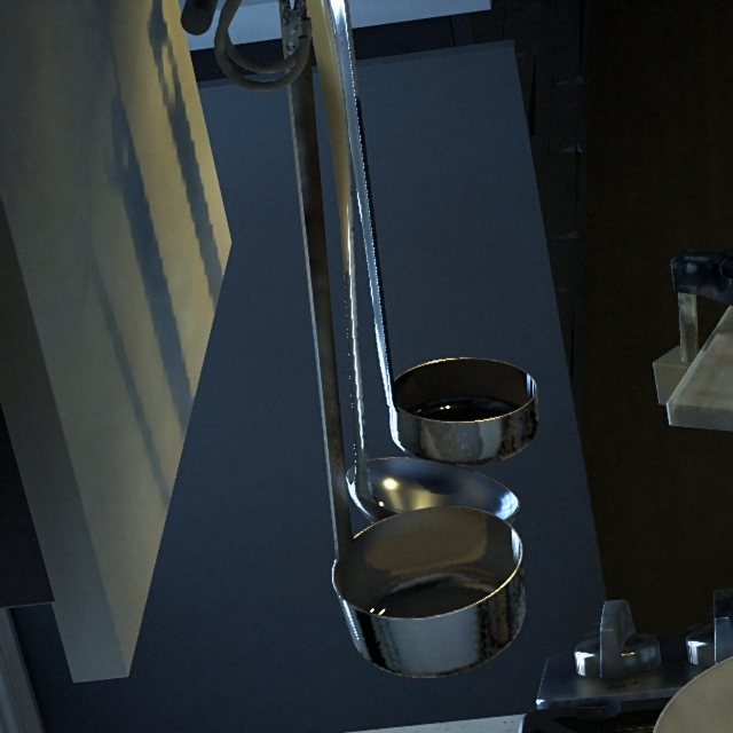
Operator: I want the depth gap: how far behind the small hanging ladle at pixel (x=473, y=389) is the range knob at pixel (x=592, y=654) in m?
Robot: The gap is 0.43m.
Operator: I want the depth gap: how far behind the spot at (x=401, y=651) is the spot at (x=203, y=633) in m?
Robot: The gap is 2.01m.
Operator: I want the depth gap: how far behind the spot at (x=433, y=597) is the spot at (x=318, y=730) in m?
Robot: The gap is 2.00m.
